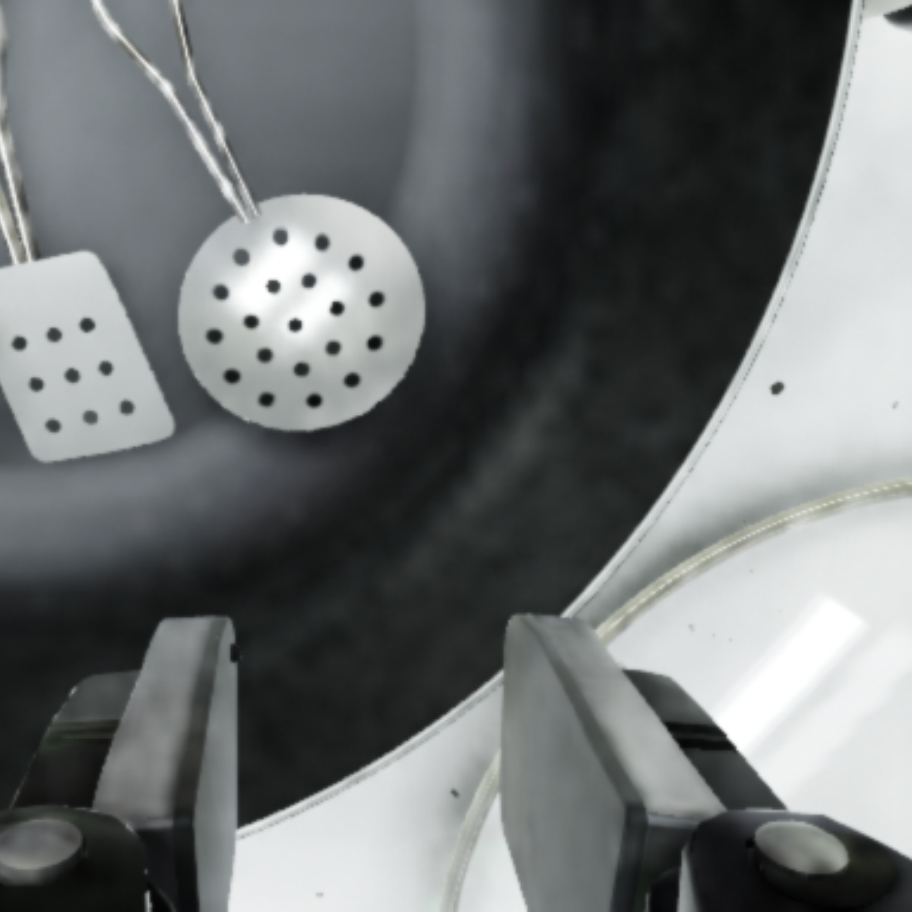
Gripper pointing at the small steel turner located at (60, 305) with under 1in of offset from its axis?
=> No.
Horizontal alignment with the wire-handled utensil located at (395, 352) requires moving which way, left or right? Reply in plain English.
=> Aligning the TCP with the wire-handled utensil located at (395, 352) requires a shift to the right.
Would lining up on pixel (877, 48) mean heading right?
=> Yes.
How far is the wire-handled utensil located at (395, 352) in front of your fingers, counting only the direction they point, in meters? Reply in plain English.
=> Depth-wise, along the approach, the wire-handled utensil located at (395, 352) lies in front of the fingers by 0.129m.
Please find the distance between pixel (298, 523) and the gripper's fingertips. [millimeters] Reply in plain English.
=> Pixel (298, 523) sits 134mm from the gripper's fingertips.
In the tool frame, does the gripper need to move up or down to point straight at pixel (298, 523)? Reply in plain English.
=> In the gripper's own frame, the vertical direction toward pixel (298, 523) is down.
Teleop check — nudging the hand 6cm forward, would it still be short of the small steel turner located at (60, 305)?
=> Yes.
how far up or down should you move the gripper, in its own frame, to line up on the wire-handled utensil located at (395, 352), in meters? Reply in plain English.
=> The TCP, moving up or down in the end effector's frame to center on the wire-handled utensil located at (395, 352), needs to go 0.018m up.
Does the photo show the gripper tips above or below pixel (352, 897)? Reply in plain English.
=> The gripper tips appear above pixel (352, 897) in the photo.
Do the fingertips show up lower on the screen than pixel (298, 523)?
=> Yes.
